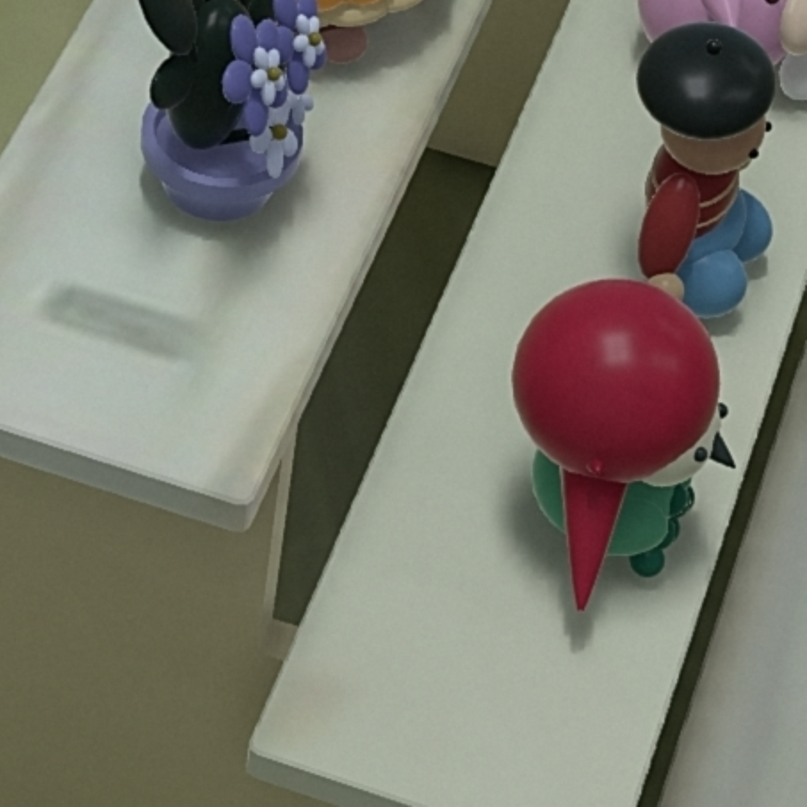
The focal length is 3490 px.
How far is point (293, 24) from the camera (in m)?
0.559
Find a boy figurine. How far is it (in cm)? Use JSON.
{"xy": [688, 66], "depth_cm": 62.1}
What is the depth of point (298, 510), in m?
0.753
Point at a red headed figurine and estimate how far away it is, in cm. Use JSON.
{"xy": [619, 342], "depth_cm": 57.4}
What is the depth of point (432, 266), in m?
0.809
